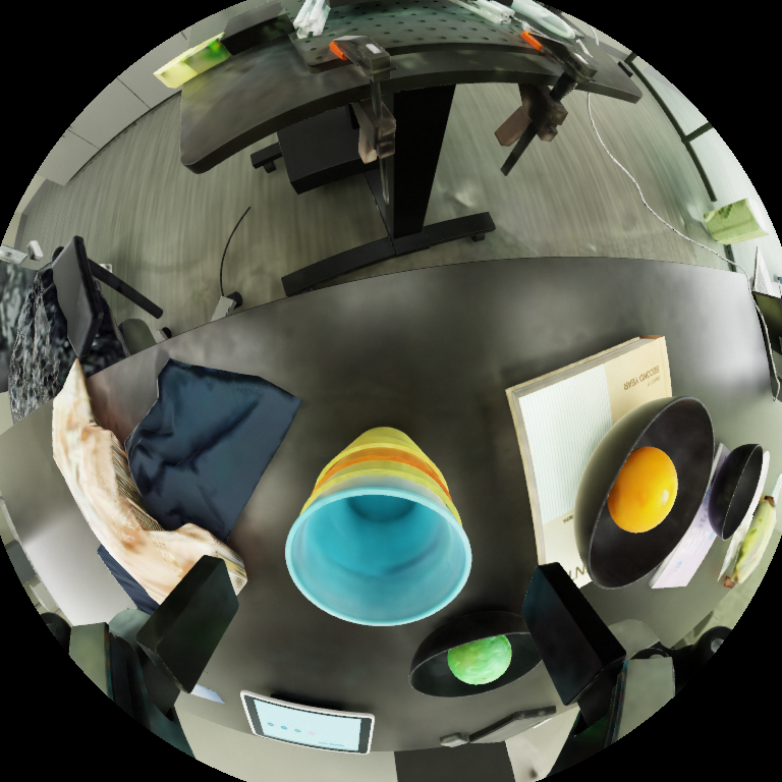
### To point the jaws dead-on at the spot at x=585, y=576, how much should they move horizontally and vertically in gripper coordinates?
right 21.8 cm, down 16.5 cm

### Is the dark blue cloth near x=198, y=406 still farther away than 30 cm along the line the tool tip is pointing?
no

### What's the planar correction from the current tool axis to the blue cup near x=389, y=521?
right 0.3 cm, down 4.7 cm

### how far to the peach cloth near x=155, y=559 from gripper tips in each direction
left 22.7 cm, down 12.2 cm, forward 8.8 cm

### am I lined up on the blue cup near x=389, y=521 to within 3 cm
no

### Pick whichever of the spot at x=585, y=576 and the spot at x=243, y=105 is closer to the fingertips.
the spot at x=585, y=576

